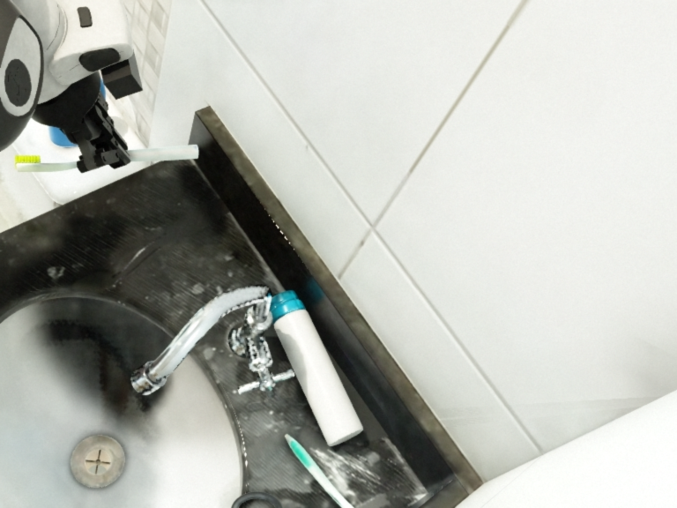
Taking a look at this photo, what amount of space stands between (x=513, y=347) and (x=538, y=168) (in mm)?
173

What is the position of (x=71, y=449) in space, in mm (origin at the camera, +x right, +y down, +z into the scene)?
(-294, 216, 887)

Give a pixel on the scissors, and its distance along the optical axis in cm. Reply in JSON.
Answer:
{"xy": [240, 501], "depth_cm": 78.2}

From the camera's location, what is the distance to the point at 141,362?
903mm

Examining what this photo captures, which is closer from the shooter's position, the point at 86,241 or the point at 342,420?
the point at 342,420

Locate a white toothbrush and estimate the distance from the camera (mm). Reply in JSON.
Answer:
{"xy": [150, 155], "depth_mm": 854}

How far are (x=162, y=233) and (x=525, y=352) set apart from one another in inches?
17.32

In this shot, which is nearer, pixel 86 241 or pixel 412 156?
pixel 412 156

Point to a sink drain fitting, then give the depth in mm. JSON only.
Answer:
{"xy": [94, 444], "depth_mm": 894}

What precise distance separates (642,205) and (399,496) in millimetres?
456

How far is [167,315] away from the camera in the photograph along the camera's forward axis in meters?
0.858

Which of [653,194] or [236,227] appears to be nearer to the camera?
[653,194]

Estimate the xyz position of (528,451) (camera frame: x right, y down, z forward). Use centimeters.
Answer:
(16.8, 17.5, 71.1)

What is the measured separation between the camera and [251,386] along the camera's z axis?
2.630 feet

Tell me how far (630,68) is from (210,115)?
0.537 meters

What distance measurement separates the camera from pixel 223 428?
860mm

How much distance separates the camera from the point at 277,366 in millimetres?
866

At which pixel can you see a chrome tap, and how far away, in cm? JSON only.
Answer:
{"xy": [154, 376], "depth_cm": 61.6}

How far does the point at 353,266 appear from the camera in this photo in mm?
811

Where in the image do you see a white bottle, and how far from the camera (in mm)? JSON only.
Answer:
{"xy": [322, 376], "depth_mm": 832}

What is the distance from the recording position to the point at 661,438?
439 millimetres

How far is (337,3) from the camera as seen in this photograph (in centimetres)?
65.5
